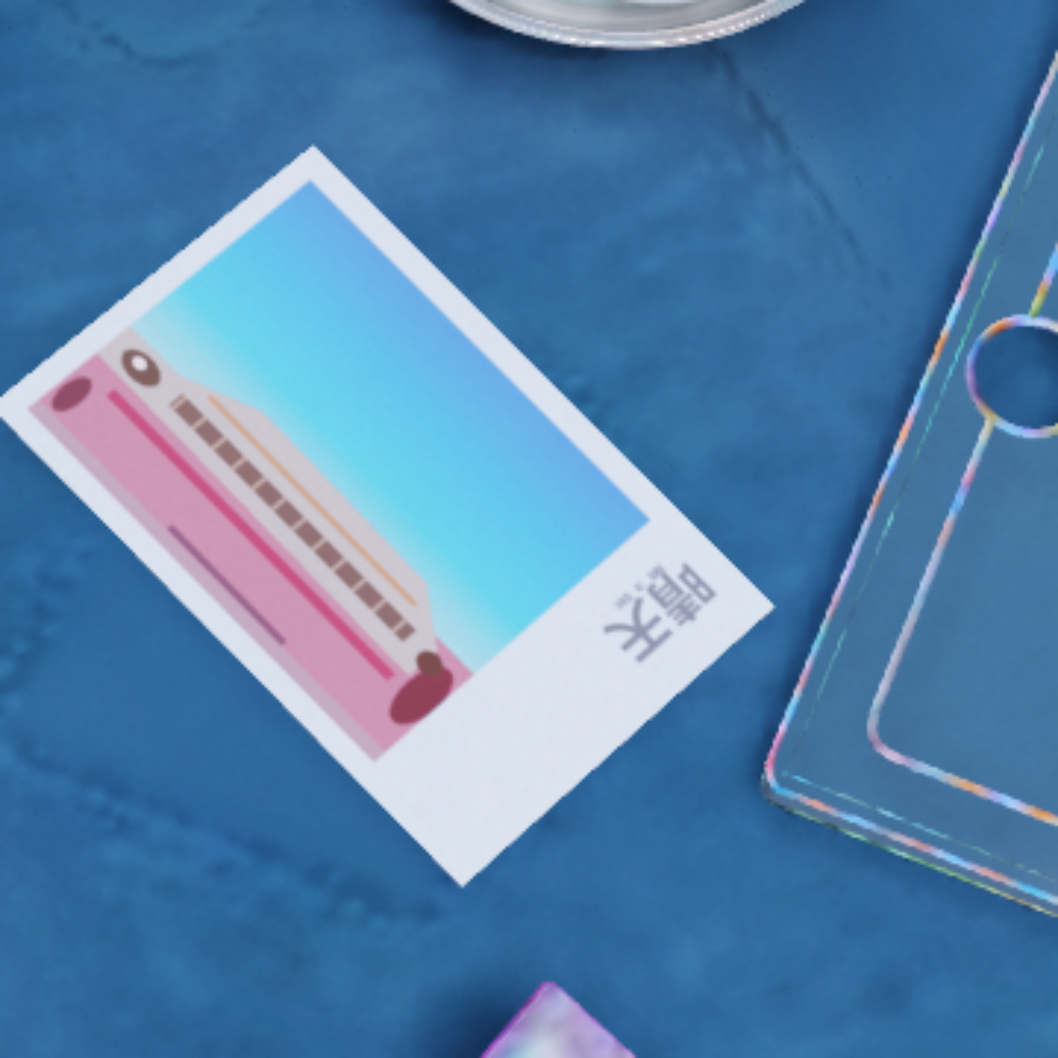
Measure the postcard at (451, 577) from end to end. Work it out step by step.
Real size ≈ 13.7 cm
Opposite edges: (153, 273), (617, 746)
Size in the image = √((617 - 153)² + (746 - 273)²) = 663 px
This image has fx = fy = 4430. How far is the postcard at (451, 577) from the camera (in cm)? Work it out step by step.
Distance from the camera = focal length × real size / size in the image = 4430 × 13.7 / 663 = 91.5 cm
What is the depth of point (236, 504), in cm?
89.5
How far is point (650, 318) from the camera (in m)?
0.921
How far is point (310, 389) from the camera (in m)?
0.905
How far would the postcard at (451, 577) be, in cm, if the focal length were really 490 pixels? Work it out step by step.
Distance from the camera = focal length × real size / size in the image = 490 × 13.7 / 663 = 10.1 cm
